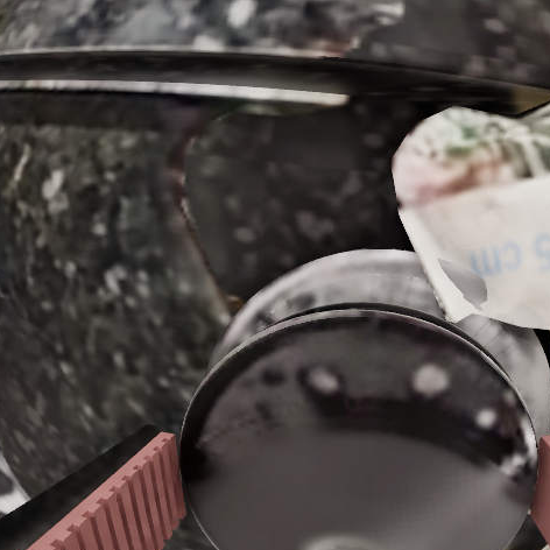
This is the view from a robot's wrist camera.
Q: distance between the spot at pixel (496,83) and the dark short cylinder near (400,469)? (Unit: inches) Round it. Return JSON.
Answer:
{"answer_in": 3}
Can you tell how far the dark short cylinder near (400,469) is from the camera? (Unit: inches) Round it. Return JSON.
Answer:
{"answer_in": 3}
How far is the spot at pixel (368,480) away from the spot at pixel (357,357)? (Unit: inches) Round it. Return JSON.
Answer:
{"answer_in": 1}
